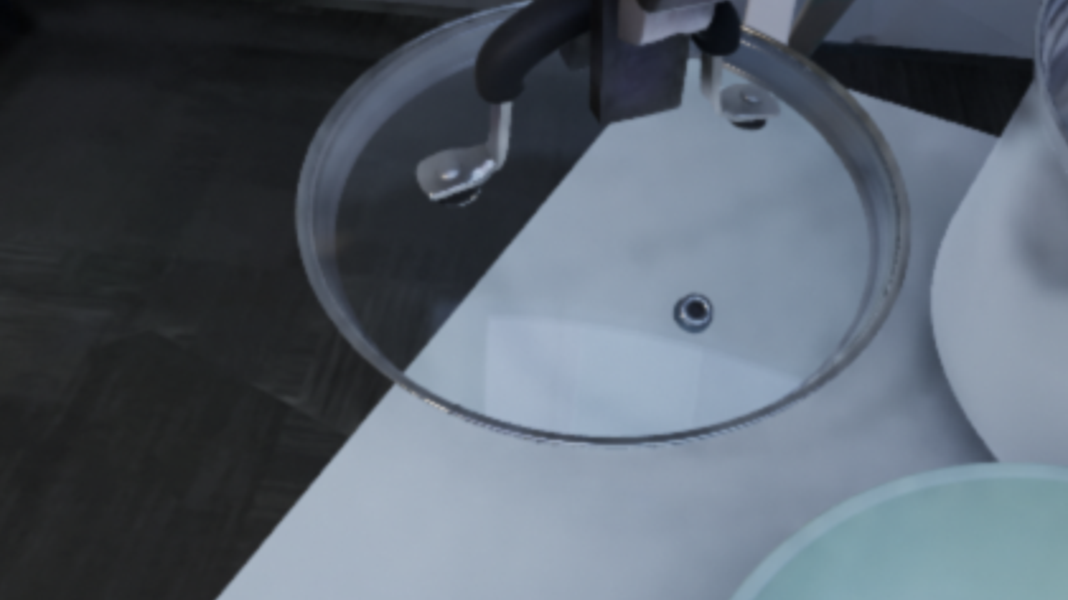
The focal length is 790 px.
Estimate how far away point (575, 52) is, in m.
0.191
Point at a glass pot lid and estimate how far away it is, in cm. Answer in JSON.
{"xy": [624, 230], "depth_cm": 19.0}
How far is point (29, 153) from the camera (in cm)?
119.1
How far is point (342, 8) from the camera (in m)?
1.435
